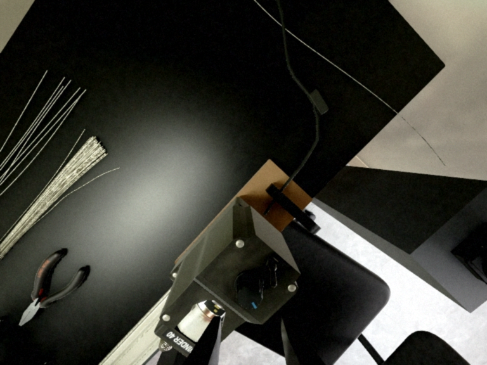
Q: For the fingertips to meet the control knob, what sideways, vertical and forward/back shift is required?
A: 0.0 centimetres left, 1.0 centimetres up, 2.0 centimetres forward.
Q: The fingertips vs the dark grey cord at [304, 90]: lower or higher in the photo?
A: Lower.
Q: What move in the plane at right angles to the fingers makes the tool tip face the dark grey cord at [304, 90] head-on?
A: 6.7 centimetres right, 17.1 centimetres up.
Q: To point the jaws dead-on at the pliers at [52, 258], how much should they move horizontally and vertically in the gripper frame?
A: 25.5 centimetres left, 3.8 centimetres down.
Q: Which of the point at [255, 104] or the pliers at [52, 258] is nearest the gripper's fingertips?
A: The point at [255, 104].
